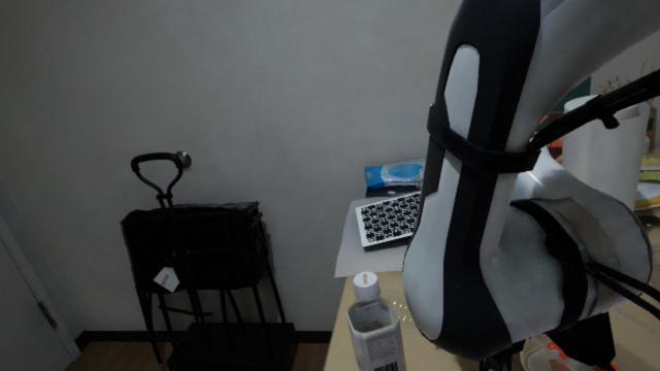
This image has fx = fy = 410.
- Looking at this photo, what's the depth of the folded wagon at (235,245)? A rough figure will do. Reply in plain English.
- Its depth is about 52 inches.
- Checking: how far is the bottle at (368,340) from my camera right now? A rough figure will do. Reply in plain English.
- 19 inches from the camera.
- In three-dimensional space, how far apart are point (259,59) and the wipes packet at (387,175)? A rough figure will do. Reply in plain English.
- Estimated: 21 inches.
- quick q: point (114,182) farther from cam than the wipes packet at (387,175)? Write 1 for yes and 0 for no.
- 1
